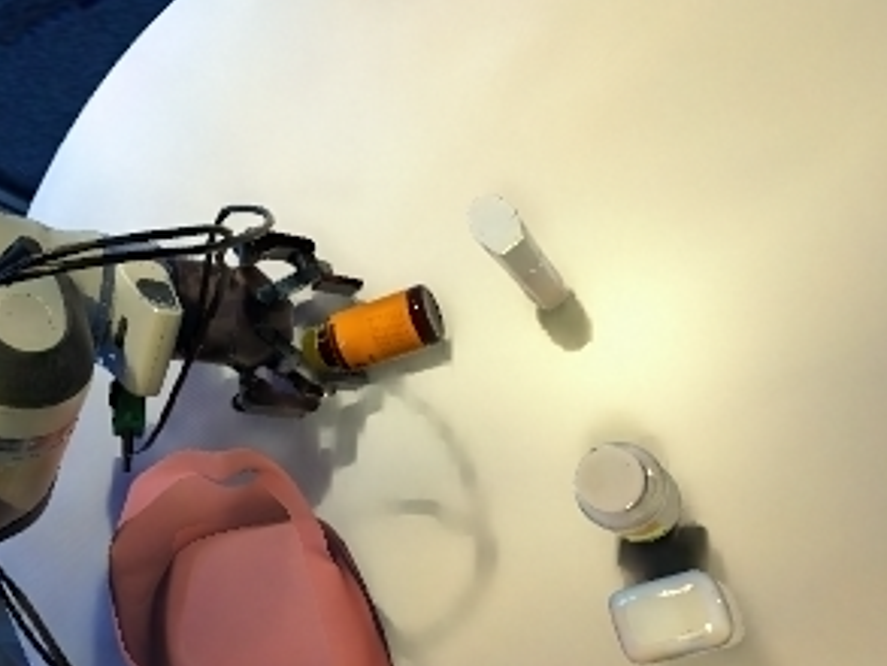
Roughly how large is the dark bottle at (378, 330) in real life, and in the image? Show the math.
True span ≈ 9.6 cm
Opposite edges: (321, 350), (438, 311)
Span in the image = √((438 − 321)² + (350 − 311)²) = 123 px
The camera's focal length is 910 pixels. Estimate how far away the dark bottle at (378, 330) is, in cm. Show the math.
Depth = focal length × true span ÷ span in the image = 910 × 9.6 ÷ 123 = 71.0 cm
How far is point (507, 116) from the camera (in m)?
0.746
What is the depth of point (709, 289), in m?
0.630
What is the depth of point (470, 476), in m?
0.673
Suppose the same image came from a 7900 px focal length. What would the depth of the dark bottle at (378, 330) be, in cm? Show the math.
Depth = focal length × true span ÷ span in the image = 7900 × 9.6 ÷ 123 = 616.6 cm
